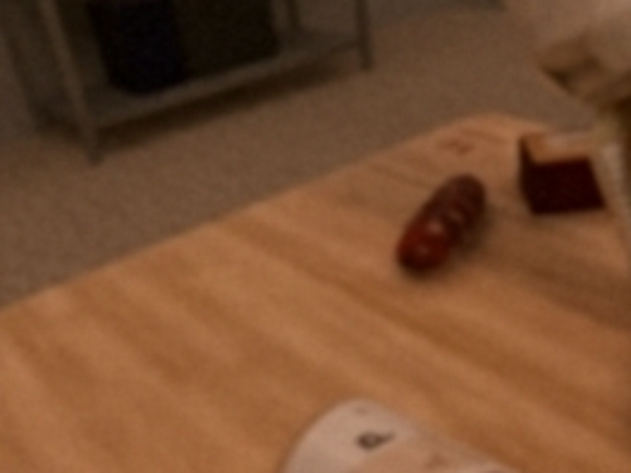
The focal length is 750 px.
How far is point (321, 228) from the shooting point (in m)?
0.581

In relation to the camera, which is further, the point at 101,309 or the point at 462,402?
the point at 101,309

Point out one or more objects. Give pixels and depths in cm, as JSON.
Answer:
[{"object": "dark red lumpy cylinder", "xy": [457, 220], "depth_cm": 50.6}]

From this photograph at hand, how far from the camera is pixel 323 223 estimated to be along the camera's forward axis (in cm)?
58.8

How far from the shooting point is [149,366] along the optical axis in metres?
0.447

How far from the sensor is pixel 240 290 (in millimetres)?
513

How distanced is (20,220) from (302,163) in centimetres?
69.7

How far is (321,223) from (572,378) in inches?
10.23

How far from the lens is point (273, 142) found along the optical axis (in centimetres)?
213.5

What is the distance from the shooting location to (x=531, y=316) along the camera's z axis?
437 mm

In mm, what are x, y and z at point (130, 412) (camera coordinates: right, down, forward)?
(-101, 97, 410)

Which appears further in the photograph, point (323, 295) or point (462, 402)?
point (323, 295)

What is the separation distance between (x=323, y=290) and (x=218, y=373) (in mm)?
101

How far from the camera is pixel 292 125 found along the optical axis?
7.357 feet

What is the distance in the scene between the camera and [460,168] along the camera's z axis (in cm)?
64.9

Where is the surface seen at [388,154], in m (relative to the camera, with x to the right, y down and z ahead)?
(0.069, -0.074, 0.700)

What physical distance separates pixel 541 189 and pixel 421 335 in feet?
0.564
